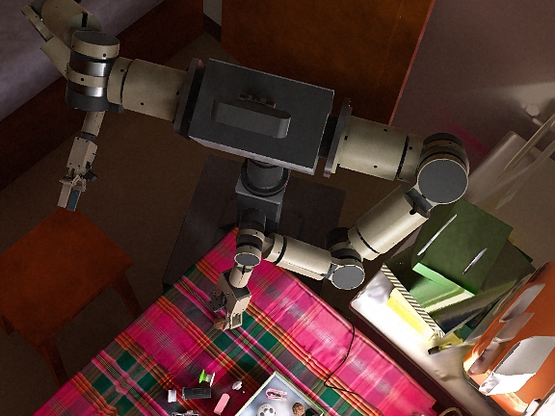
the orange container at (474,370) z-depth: 1.82 meters
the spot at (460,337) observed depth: 2.08 meters
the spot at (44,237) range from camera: 2.47 meters
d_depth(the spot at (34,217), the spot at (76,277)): 0.58 meters
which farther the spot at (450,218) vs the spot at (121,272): the spot at (121,272)
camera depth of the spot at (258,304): 2.10 meters
